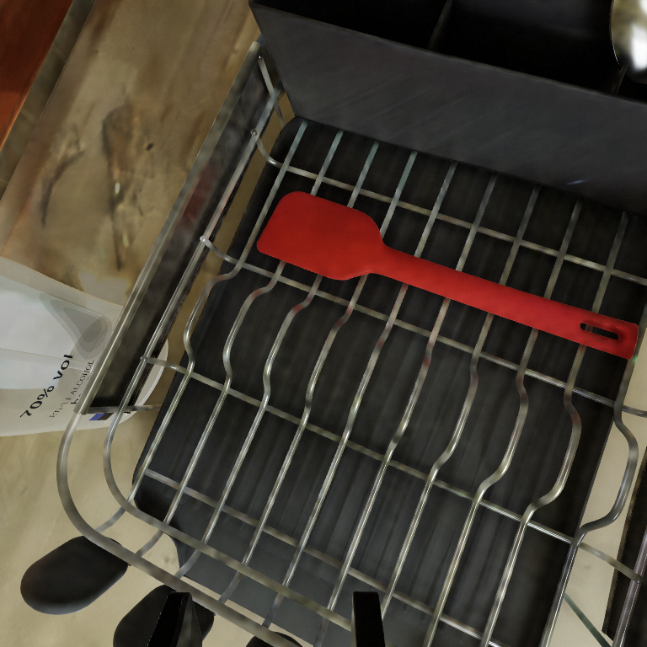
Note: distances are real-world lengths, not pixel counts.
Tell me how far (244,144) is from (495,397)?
0.849ft

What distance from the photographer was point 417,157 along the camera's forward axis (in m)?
0.335

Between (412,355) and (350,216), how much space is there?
11.2 centimetres

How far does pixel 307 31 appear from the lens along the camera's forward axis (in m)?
0.237

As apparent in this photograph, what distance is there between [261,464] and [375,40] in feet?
0.923

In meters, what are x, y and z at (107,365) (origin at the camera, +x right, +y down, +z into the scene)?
(-0.124, 0.024, 0.242)

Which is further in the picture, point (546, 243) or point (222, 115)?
point (546, 243)

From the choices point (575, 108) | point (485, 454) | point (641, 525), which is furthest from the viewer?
point (485, 454)

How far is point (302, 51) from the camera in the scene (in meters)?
0.257

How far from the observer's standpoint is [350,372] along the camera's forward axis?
317mm

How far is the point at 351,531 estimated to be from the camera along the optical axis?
30.0 centimetres

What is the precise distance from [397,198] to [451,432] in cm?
17.5

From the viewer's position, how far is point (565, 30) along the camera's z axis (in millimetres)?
226

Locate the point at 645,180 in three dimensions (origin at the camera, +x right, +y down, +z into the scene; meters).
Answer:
(0.190, -0.084, 0.248)

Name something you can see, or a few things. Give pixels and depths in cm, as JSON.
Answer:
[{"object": "red spatula", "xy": [338, 228], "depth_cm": 30.5}, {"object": "dish drying rack", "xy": [134, 330], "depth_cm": 26.6}]

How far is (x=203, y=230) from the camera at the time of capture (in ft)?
0.980

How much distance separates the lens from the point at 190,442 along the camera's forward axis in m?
0.324

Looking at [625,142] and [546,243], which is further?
[546,243]
